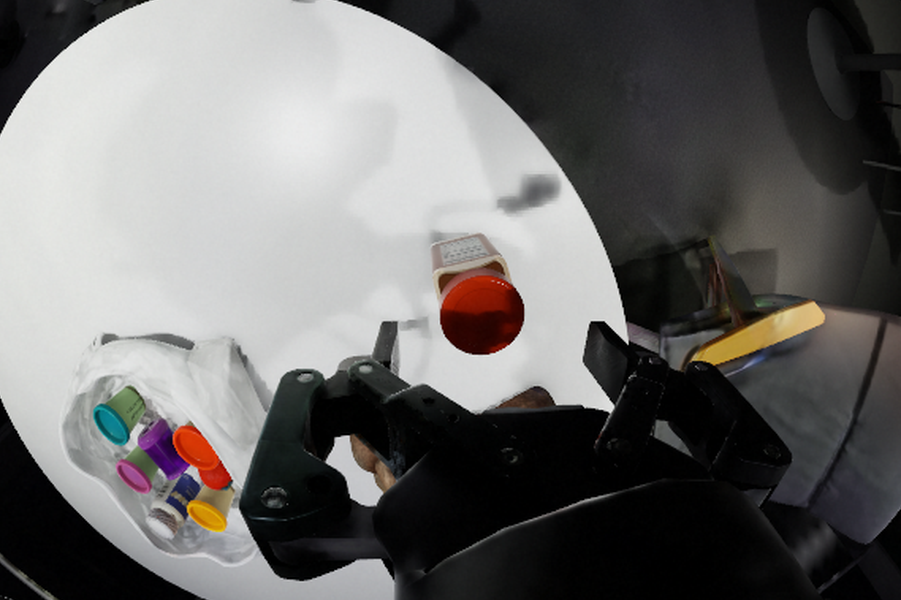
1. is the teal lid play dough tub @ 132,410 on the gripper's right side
No
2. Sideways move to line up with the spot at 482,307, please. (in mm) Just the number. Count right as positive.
-3
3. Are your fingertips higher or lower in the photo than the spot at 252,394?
Higher
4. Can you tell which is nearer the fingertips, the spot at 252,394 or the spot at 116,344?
spot at 252,394
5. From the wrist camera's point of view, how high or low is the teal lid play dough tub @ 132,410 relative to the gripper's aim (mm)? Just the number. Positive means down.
+138
